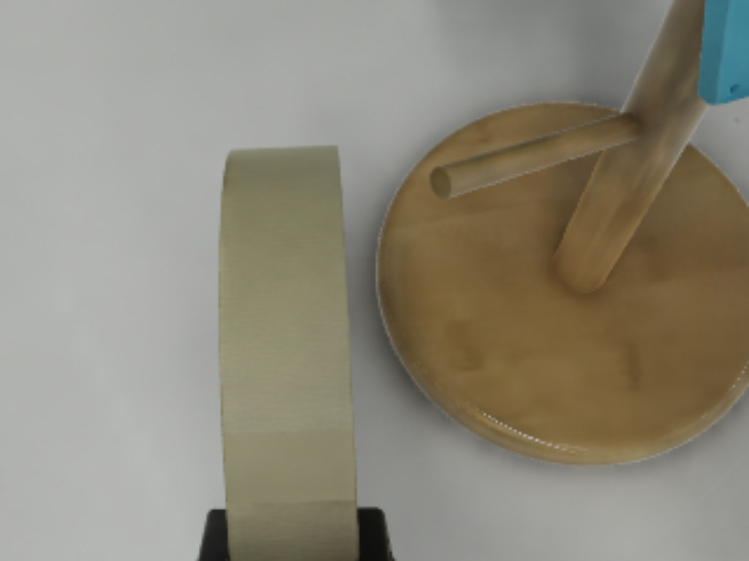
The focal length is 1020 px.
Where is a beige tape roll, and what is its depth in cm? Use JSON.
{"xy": [264, 287], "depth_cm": 18.9}
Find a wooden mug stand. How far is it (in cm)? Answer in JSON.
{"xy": [557, 294], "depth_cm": 41.5}
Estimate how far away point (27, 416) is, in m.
0.415
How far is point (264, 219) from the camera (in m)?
0.197
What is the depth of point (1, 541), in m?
0.396
